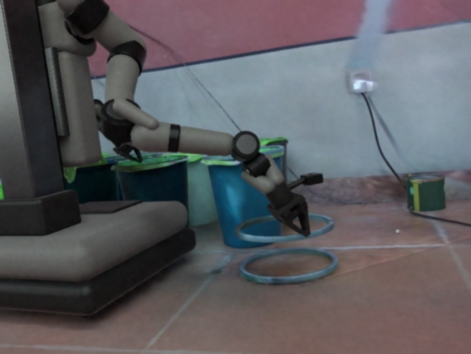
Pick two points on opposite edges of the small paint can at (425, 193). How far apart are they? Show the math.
Physical size ≈ 10.6 cm
Edge pixels: (425, 182), (426, 211)
Apparent size = √((426 - 425)² + (211 - 182)²) = 29 px
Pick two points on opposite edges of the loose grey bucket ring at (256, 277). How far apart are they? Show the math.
Physical size ≈ 25.3 cm
Edge pixels: (239, 268), (337, 261)
Apparent size = √((337 - 239)² + (268 - 261)²) = 98 px
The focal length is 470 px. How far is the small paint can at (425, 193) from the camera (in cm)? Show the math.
Depth = focal length · physical size / apparent size = 470 · 10.6 / 29 = 171.8 cm
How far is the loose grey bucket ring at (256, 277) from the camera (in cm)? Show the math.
Depth = focal length · physical size / apparent size = 470 · 25.3 / 98 = 121.3 cm
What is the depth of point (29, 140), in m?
1.085
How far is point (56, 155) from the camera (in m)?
1.160
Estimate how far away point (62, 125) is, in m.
1.178
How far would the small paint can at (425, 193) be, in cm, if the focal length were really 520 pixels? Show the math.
Depth = focal length · physical size / apparent size = 520 · 10.6 / 29 = 190.1 cm
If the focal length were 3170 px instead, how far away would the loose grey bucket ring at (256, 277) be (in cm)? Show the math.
Depth = focal length · physical size / apparent size = 3170 · 25.3 / 98 = 818.4 cm
